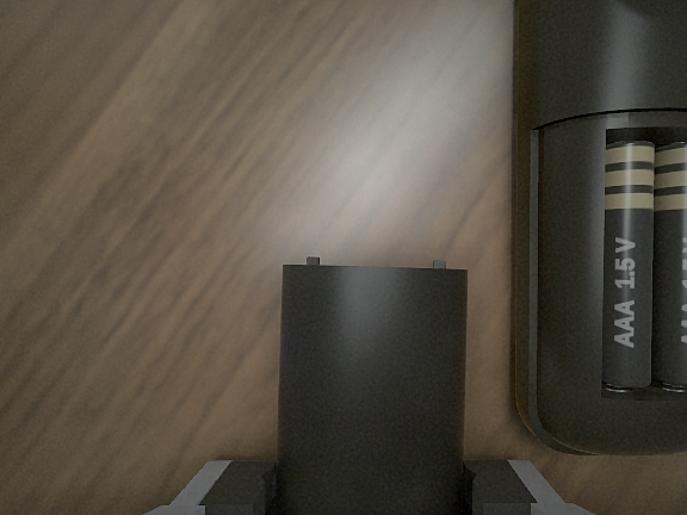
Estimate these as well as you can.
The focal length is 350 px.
(1) camera to point (325, 247) distance pls
(Unit: cm) No need to be exact. Tell me briefly.
Solution: 8 cm.
(2) How far off is point (131, 200) from whoever took this picture? (Unit: cm) No need to be exact. Tell me briefly.
Solution: Depth: 8 cm.
(3) Quick one: depth of point (187, 204)? (Unit: cm) No need to be exact. Tell me briefly.
Solution: That's 8 cm.
(4) Quick sanity check: point (107, 482) more than 20 cm out from the camera? Reply YES or NO.
Solution: NO.
(5) So how far away from us is point (340, 398) in this picture? (Unit: cm) No need to be exact. Tell me briefly.
Solution: Estimated at 7 cm.
(6) Let me know the depth of point (61, 84). (Unit: cm) No need to be exact. Tell me briefly.
Solution: Looks like 8 cm.
(7) How far away does point (38, 155) sit from the point where this was shot? (Unit: cm) No need to be exact. Tell me briefly.
Solution: Approximately 8 cm.
